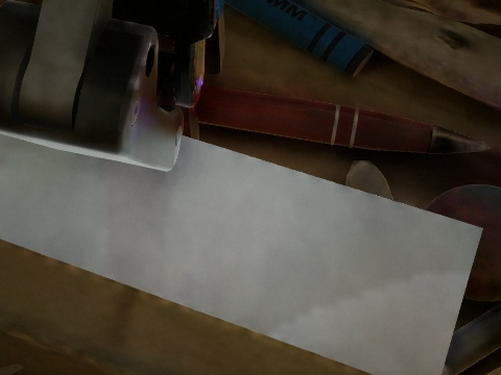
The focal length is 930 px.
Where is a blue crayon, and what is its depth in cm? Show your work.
Pixel: (324, 34)
Endpoints: (290, 40), (307, 11)
Span in pixels = sqrt((307 - 290)^2 + (40 - 11)^2) = 34 px
Physical span ≈ 1.0 cm
Depth = focal length * physical span / span in pixels = 930 * 1.0 / 34 = 27.4 cm
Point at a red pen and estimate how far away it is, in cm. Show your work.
Pixel: (326, 128)
Endpoints: (340, 145), (346, 106)
Span in pixels = sqrt((346 - 340)^2 + (145 - 106)^2) = 39 px
Physical span ≈ 1.1 cm
Depth = focal length * physical span / span in pixels = 930 * 1.1 / 39 = 26.2 cm
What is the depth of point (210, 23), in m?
0.188
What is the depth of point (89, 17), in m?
0.150
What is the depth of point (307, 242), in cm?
21.2
